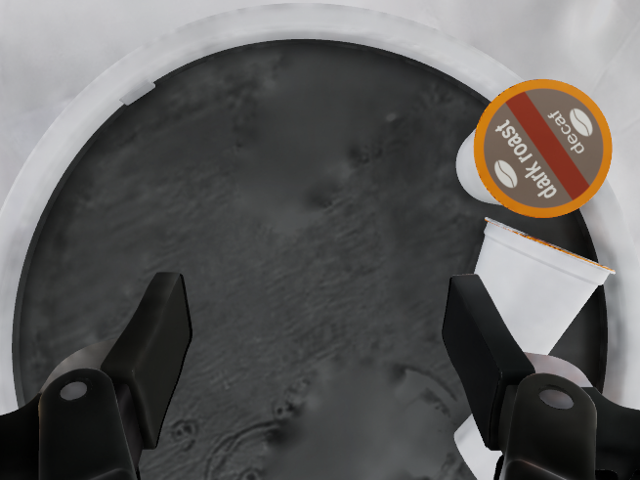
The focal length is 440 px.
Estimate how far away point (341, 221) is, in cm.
20.2
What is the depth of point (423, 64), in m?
0.201
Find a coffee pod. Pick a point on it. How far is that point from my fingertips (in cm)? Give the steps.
Where the fingertips would meet: pixel (316, 290), depth ≈ 12.8 cm
Coffee pod: pixel (526, 163), depth ≈ 15.9 cm
Ahead = object depth − fingertip depth = 15.9 − 12.8 = 3.1 cm
Right of the fingertips ≈ 7.6 cm
Down from the fingertips ≈ -4.1 cm
Distance = √(ahead² + right² + down²) = √(3.1² + 7.6² + (-4.1)²) = 9.2 cm
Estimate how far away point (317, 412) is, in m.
0.202
